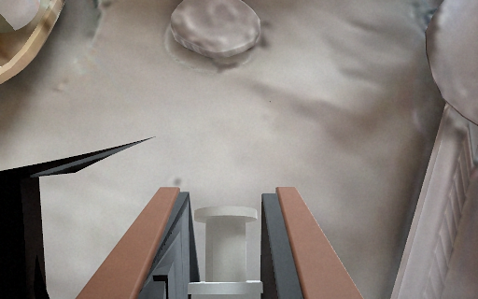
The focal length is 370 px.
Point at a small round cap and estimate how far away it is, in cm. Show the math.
Location: (199, 26)
Edges: (171, 29), (260, 29)
Size in pixels = 260 - 171 = 89 px
Real size ~ 3.3 cm
Distance = focal length * real size / size in pixels = 370 * 3.3 / 89 = 13.7 cm
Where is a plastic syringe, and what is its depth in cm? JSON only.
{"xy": [219, 224], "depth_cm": 8.1}
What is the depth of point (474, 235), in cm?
11.6
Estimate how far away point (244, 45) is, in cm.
13.7
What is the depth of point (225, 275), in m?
0.08
